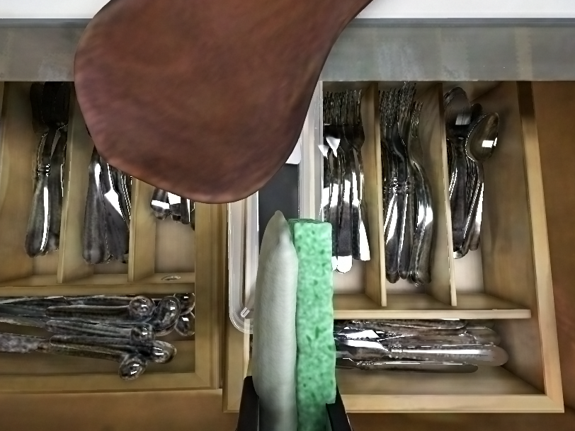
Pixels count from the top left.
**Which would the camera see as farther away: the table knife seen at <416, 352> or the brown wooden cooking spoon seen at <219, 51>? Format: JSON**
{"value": "table knife"}

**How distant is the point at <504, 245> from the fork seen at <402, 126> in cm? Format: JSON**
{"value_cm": 16.1}

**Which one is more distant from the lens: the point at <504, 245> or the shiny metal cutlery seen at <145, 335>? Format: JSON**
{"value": "point at <504, 245>"}

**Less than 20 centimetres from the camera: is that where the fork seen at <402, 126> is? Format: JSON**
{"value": false}

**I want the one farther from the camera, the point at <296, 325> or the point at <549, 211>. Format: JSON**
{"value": "point at <549, 211>"}

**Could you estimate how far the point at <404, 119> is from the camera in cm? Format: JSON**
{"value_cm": 24.7}

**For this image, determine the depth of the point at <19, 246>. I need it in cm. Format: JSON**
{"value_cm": 22.8}

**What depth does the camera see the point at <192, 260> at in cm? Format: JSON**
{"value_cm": 25.6}

